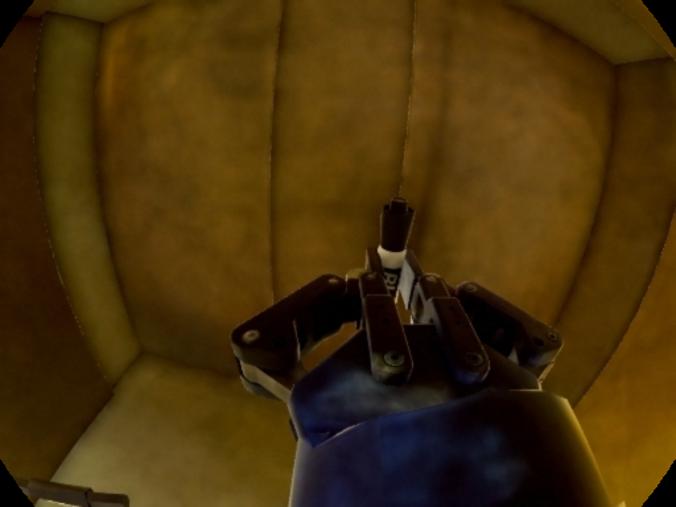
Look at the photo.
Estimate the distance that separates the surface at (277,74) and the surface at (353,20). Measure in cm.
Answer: Around 6.1cm.
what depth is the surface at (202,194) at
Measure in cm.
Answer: Approximately 17.7cm.
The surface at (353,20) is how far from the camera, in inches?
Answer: Close to 5.1in.
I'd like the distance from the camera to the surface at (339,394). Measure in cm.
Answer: Depth: 6.7cm.
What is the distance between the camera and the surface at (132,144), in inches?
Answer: About 6.4in.
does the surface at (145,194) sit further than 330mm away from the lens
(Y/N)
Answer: N
